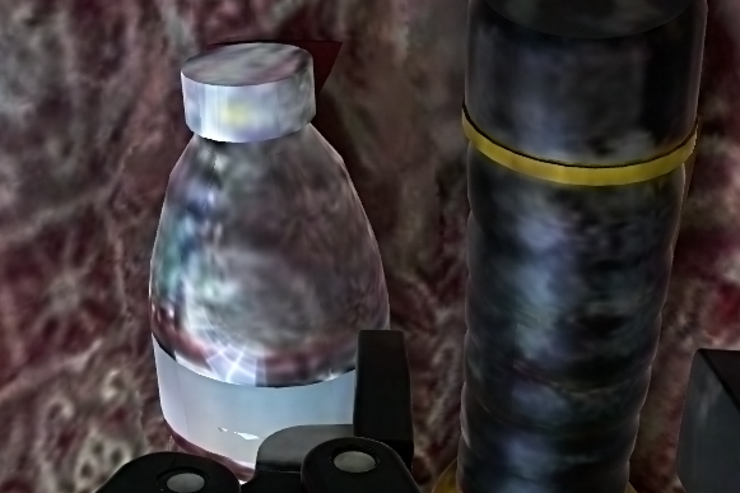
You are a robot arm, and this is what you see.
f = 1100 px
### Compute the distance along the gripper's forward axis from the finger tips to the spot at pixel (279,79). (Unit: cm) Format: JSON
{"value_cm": 7.9}

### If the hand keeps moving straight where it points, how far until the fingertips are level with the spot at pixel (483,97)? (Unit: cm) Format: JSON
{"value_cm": 7.6}

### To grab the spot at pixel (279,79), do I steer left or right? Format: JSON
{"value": "left"}

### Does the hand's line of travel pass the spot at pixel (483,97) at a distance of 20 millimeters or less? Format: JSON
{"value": false}

